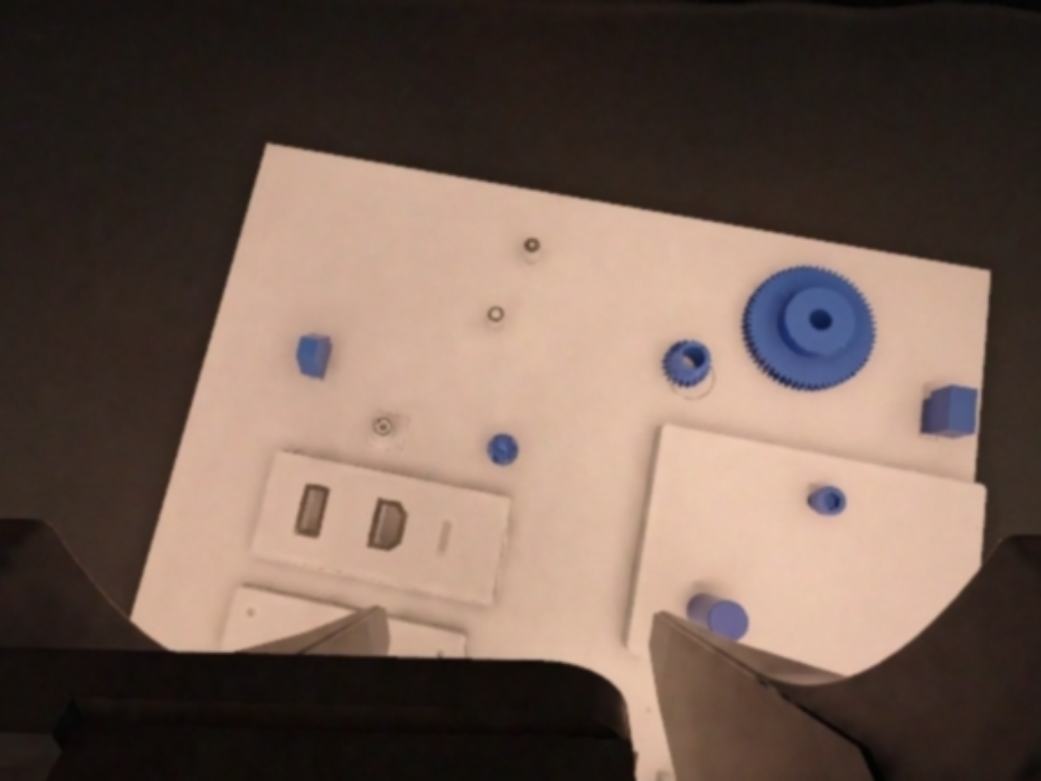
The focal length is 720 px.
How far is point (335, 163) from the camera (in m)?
0.385
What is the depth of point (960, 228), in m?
0.376
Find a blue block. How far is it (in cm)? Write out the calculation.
Location: (953, 409)
Edges: (922, 409), (975, 413)
Size in pixels = √((975 - 922)² + (413 - 409)²) = 53 px
Physical size ≈ 2.6 cm
Distance from the camera = focal length · physical size / size in pixels = 720 · 2.6 / 53 = 35.3 cm
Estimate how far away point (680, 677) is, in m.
0.129
